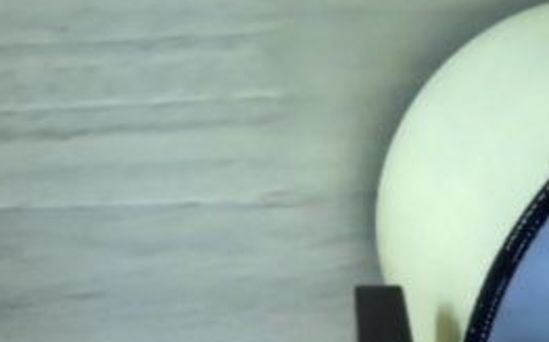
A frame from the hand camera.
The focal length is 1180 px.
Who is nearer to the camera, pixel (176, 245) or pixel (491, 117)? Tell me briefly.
Pixel (491, 117), it seems.
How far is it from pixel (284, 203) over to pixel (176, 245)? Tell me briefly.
Just about 23 millimetres.
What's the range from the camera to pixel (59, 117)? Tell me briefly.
220 millimetres, roughly.
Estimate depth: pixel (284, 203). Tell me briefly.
230 millimetres.
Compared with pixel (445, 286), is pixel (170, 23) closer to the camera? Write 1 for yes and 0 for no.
0
